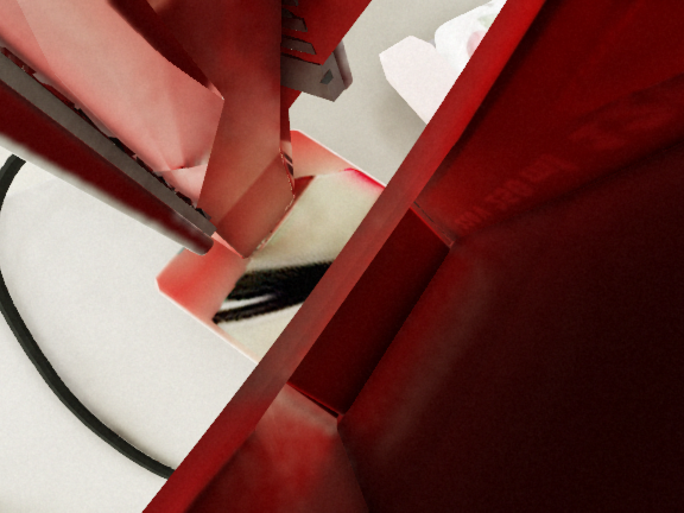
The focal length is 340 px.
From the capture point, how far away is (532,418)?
0.186 feet

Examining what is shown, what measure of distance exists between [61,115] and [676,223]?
89 millimetres

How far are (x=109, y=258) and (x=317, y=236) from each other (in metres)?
0.142

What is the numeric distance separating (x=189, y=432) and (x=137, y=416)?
1.20 inches

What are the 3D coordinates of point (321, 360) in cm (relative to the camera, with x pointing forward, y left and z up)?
(14.1, 0.8, -4.2)

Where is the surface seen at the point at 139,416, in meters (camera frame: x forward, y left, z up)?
(0.212, 0.116, -0.093)

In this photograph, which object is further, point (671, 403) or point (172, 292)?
point (172, 292)

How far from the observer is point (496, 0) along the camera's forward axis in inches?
9.93

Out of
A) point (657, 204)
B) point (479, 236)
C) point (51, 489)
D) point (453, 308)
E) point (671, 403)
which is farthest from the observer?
point (51, 489)

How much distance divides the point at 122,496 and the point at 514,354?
9.44 inches

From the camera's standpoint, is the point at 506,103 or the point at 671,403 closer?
the point at 671,403

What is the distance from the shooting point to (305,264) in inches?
5.63

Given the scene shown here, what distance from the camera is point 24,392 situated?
0.657 feet

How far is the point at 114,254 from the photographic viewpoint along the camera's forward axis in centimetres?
21.4

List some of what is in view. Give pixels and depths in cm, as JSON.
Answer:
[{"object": "black iron cord", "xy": [111, 436], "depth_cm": 20.3}]

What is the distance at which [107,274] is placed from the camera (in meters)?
0.213

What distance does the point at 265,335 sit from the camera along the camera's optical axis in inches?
5.36

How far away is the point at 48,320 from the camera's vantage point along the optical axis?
0.205 meters
